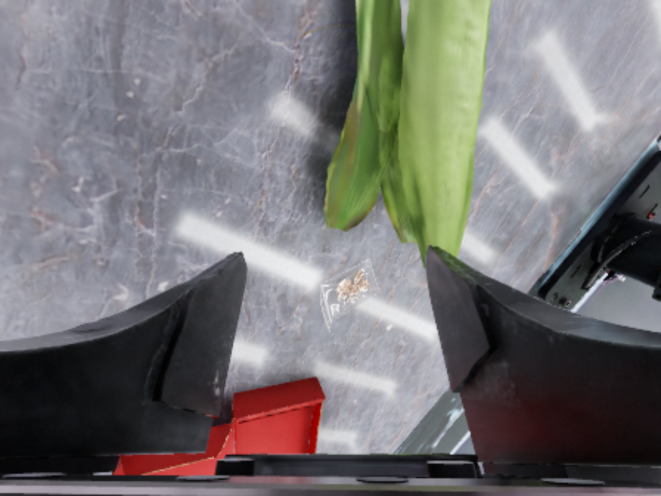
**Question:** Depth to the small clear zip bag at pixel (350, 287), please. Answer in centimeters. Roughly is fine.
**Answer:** It's 25 cm away.

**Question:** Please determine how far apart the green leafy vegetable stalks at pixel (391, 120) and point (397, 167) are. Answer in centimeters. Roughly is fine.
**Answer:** It comes to 3 cm.

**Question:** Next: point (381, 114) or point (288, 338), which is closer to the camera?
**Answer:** Point (381, 114) is closest.

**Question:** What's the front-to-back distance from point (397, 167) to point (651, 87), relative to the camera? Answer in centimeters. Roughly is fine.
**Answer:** Close to 10 cm.

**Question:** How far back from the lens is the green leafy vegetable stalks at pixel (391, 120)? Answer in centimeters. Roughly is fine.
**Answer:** Roughly 18 cm from the viewpoint.

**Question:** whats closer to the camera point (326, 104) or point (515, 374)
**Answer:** The closer one is point (515, 374).

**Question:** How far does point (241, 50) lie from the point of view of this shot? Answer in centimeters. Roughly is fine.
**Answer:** Roughly 17 cm.

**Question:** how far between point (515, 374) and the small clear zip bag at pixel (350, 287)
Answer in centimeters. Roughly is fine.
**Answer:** Roughly 18 cm in a straight line.

